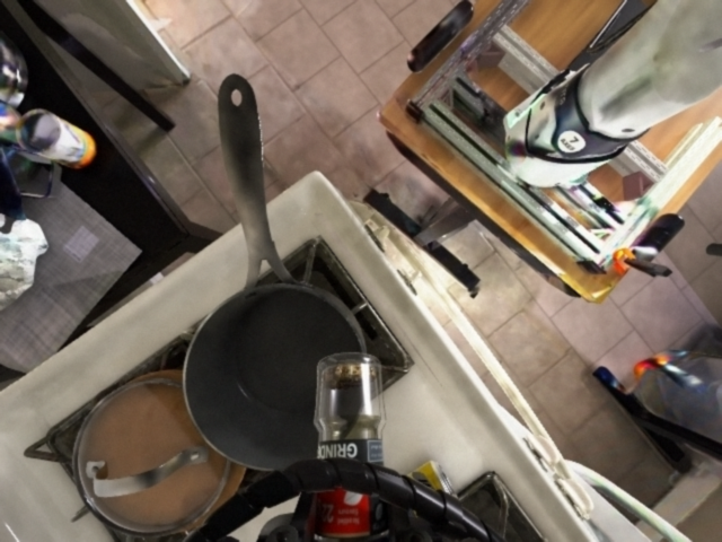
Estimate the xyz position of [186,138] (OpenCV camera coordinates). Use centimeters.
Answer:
(-84.4, -64.2, 126.1)

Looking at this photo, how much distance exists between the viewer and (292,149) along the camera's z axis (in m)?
1.273

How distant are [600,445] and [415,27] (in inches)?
88.63

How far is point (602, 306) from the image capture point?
1.287m

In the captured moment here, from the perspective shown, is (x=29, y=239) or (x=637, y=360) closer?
(x=29, y=239)

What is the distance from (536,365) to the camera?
1.269 meters

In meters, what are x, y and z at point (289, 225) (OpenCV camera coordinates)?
(-0.097, -0.062, 0.353)

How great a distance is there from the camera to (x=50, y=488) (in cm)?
33.3

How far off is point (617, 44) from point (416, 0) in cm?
149.3

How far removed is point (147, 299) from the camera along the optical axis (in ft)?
1.092

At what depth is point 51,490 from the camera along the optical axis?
33.3 centimetres

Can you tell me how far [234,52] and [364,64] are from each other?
2.118ft

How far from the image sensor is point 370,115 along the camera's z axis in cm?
128.8

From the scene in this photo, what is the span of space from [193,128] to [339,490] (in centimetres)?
160.6

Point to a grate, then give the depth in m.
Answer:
(32, 448), 0.309 m

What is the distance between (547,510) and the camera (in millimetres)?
350

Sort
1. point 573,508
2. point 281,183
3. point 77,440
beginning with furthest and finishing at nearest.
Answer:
point 281,183 → point 573,508 → point 77,440

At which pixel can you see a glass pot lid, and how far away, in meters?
(125,440), 0.275 meters

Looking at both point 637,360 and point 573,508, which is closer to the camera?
point 573,508
